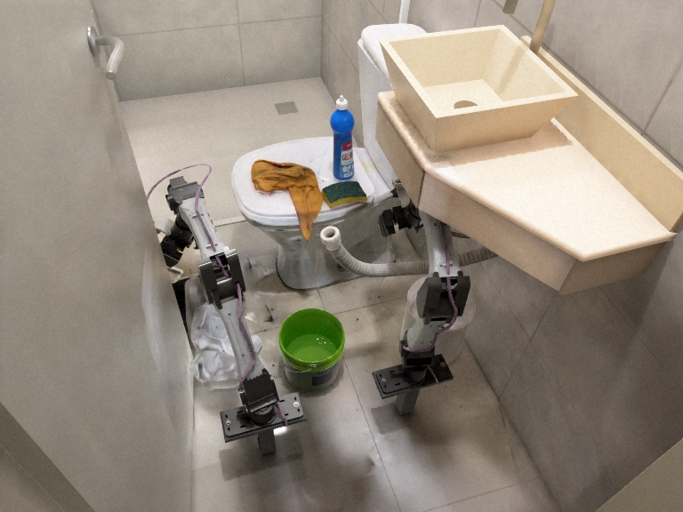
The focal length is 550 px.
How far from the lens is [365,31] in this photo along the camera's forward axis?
1603 millimetres

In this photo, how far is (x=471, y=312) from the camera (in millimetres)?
1636

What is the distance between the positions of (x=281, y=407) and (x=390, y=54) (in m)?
0.893

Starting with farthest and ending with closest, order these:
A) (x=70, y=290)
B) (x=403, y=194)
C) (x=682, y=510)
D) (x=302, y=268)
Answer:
1. (x=302, y=268)
2. (x=403, y=194)
3. (x=682, y=510)
4. (x=70, y=290)

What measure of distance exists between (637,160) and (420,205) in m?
0.397

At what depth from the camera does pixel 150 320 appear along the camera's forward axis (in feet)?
3.831

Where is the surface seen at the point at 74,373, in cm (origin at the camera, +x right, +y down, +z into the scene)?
(-33.7, 14.8, 69.0)

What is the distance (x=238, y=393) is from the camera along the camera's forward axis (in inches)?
51.54

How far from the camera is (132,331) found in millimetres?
1001

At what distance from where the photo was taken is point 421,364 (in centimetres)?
143.5

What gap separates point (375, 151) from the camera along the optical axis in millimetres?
1734

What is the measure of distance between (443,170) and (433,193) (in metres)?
0.061

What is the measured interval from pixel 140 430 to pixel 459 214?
2.343 ft

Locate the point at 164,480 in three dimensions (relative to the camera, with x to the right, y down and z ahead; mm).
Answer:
(-371, 472, 1153)

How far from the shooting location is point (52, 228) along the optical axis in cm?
66.4

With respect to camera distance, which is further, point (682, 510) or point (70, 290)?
point (682, 510)

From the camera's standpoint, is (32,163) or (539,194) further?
(539,194)
